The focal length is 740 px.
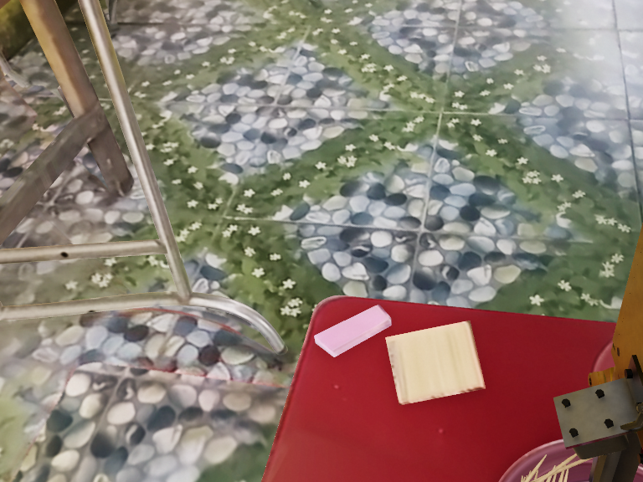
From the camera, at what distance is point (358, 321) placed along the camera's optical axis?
0.59 m

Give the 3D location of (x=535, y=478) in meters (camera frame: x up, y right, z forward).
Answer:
(-0.155, 0.140, 0.486)

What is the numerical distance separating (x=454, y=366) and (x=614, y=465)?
141mm

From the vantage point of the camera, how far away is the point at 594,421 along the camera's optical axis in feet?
1.11

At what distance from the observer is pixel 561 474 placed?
48.6 cm

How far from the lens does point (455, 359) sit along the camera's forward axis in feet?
1.83

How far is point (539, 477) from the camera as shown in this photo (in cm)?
48.2

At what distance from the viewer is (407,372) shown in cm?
55.8

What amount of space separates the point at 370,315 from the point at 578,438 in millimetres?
271

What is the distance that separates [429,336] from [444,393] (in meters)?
0.05

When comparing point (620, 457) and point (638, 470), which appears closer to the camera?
point (620, 457)

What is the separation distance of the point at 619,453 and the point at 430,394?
0.470ft

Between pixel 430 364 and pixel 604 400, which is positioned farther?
pixel 430 364

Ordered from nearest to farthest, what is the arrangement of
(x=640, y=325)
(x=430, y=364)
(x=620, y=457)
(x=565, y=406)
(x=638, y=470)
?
(x=640, y=325)
(x=565, y=406)
(x=620, y=457)
(x=638, y=470)
(x=430, y=364)

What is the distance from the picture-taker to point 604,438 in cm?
33.3

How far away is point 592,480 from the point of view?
46.3cm

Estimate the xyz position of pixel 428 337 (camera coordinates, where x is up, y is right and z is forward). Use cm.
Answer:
(-7.5, 8.3, 57.8)
